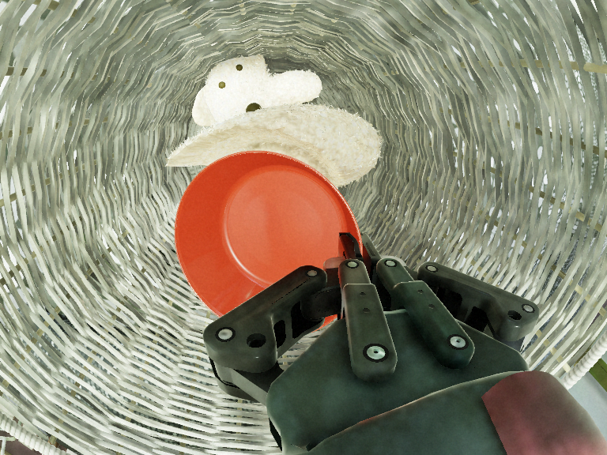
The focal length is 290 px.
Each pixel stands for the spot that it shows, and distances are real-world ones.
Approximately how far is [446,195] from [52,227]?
232mm

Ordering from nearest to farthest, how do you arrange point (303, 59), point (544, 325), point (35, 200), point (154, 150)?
point (35, 200) → point (154, 150) → point (303, 59) → point (544, 325)

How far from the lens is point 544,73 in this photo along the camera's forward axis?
0.067 m

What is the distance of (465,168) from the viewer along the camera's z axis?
14.8cm

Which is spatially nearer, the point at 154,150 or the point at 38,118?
the point at 38,118

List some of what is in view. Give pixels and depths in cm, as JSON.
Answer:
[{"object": "cream plush toy", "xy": [236, 108], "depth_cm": 20.2}, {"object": "wicker basket", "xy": [311, 32], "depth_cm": 15.7}]

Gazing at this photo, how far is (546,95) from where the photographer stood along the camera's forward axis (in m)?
0.072

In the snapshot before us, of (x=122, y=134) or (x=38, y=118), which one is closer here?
(x=38, y=118)

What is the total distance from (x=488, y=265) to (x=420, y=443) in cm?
14.5

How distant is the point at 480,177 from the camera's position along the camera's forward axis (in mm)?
138

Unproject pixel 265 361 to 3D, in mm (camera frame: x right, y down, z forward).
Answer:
(-11, 39, 77)

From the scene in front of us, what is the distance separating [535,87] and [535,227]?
0.329 m

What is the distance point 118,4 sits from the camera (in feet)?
0.216

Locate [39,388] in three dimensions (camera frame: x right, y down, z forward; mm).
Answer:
(-125, 76, 79)

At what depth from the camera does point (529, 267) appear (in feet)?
0.371

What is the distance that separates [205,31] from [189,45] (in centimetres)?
1.8

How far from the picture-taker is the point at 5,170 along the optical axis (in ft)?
0.218

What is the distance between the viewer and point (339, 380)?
0.068m
